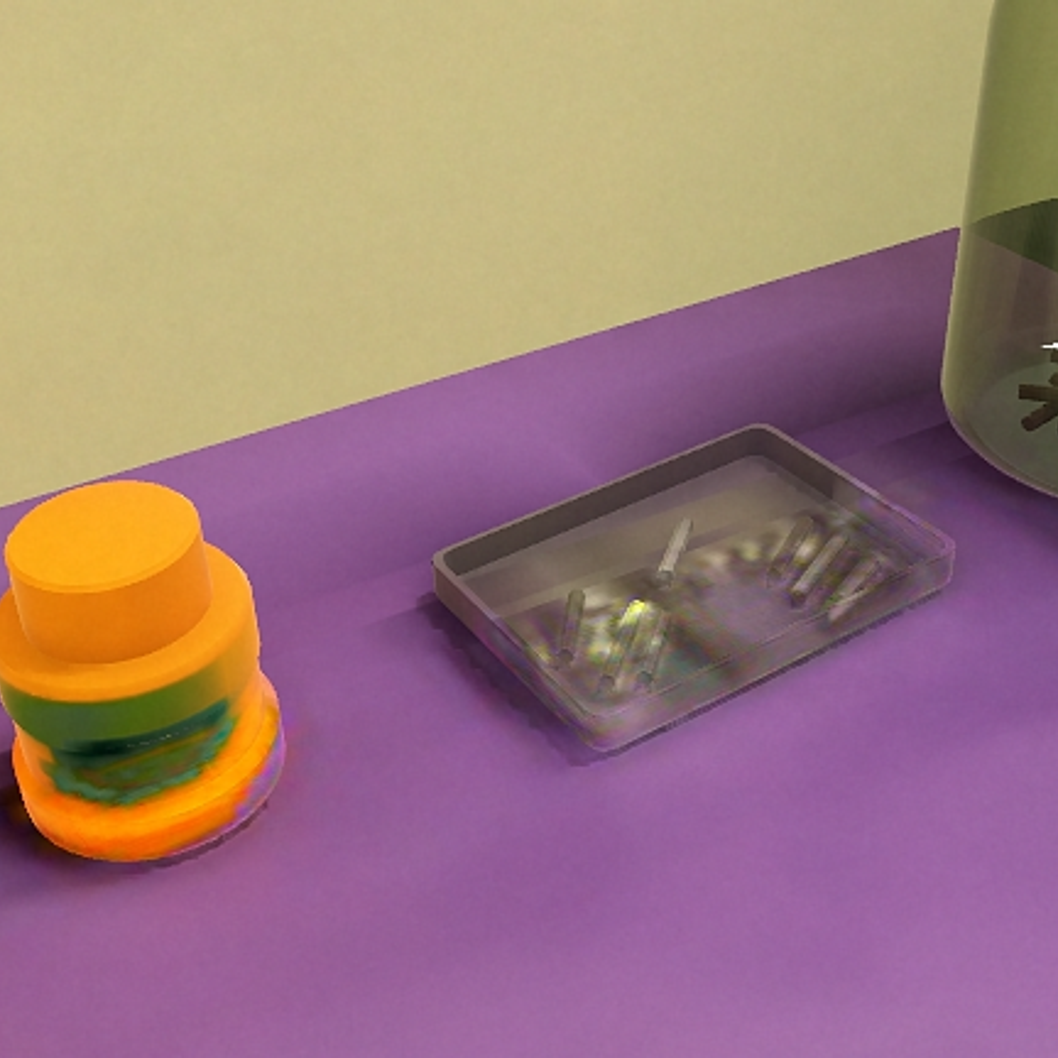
open gripper how much for the orange container at pixel (101, 728), in cm?
Answer:
4.9 centimetres.
What is the length of the orange container at pixel (101, 728) at its widest or tallest, whichever is longer, in cm?
Answer:
7.3 centimetres.
Estimate how far from the lens the orange container at pixel (101, 728) is. Use cm.
Answer:
26.0 centimetres.
